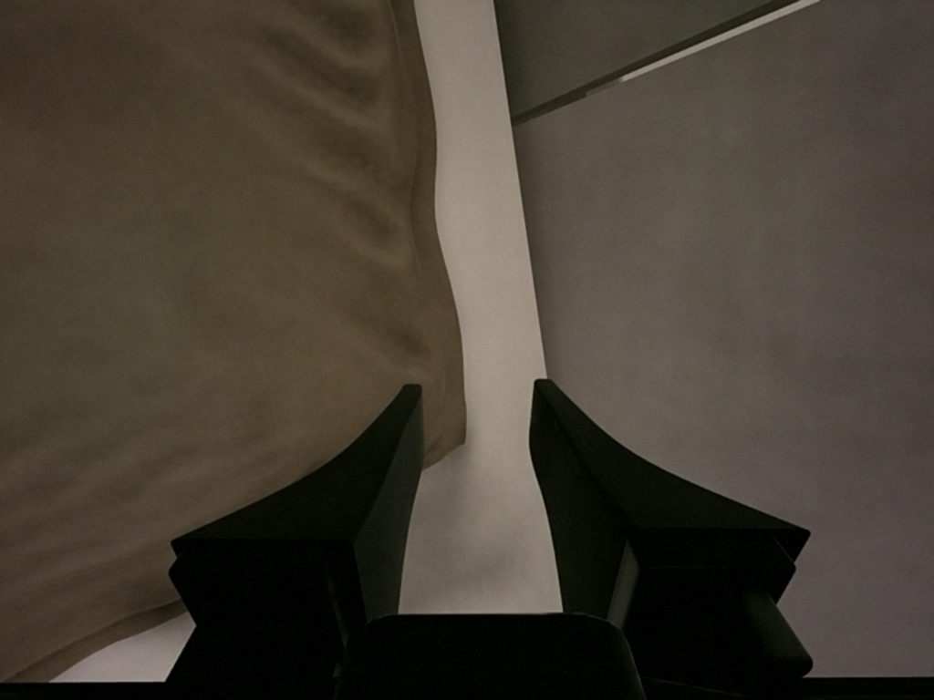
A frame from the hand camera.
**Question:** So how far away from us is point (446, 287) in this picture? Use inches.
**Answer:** 6.8 in

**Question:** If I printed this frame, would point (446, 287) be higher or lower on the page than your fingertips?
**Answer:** higher

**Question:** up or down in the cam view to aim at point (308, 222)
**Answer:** up

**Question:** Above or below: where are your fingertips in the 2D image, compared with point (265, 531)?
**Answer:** above

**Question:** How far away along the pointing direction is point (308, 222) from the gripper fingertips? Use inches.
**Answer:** 1.2 in

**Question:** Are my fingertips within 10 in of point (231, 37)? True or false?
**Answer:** true

